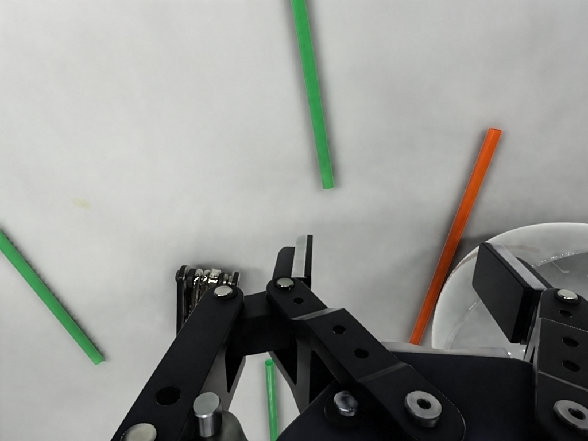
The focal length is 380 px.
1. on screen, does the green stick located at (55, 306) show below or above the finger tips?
The green stick located at (55, 306) appears below the finger tips in the picture.
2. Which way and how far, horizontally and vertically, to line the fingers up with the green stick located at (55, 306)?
Approximately 0.240 meters left and 0.102 meters down.
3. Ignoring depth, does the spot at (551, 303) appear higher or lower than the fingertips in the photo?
The spot at (551, 303) is lower in the photo.
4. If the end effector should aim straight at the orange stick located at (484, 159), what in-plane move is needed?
Approximately 0.073 meters right and 0.023 meters up.
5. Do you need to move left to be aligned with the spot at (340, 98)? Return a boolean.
True
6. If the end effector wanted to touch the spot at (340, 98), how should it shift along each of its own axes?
The gripper should go 0.019 meters left, 0.059 meters up and 0.096 meters forward.
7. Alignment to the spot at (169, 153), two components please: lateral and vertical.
Shift it 0.132 meters left and 0.023 meters up.
